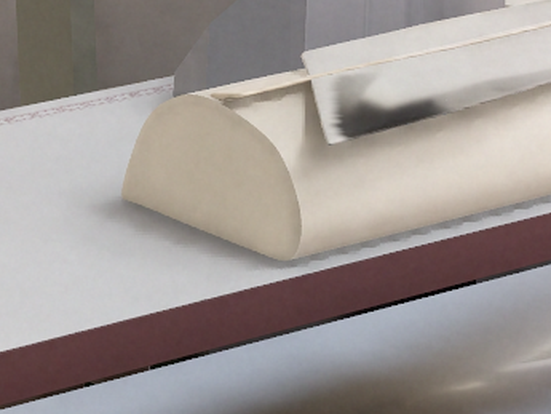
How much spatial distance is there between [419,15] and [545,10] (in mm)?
170

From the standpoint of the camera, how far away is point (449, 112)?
249.1 cm

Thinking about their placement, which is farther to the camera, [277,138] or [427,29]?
[427,29]

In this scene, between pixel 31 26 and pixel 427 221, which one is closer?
pixel 427 221

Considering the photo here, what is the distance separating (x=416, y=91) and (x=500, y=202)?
12.6cm

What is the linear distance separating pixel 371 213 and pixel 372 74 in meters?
0.123

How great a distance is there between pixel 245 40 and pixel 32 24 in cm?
184.6

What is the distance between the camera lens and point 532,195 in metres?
2.600

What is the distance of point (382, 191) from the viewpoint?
249.3 cm

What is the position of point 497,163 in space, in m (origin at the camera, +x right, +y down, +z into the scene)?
(0.174, -0.034, 2.558)

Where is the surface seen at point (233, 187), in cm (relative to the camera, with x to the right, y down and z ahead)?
(-3.2, -1.5, 251.3)

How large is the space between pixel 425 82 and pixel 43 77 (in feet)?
7.132

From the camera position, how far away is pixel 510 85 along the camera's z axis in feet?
8.352

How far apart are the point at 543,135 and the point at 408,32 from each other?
0.151 meters

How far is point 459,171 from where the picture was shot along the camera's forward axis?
253.6 cm

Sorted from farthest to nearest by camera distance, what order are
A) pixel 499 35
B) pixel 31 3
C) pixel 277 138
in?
1. pixel 31 3
2. pixel 499 35
3. pixel 277 138

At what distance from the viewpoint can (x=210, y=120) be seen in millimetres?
2522

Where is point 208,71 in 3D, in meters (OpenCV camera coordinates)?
(-0.059, -0.119, 2.864)

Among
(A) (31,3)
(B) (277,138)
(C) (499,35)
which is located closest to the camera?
(B) (277,138)

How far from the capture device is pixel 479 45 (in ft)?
8.654

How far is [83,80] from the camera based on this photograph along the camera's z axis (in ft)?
15.128

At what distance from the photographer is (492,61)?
2.601 meters

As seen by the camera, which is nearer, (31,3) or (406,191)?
(406,191)
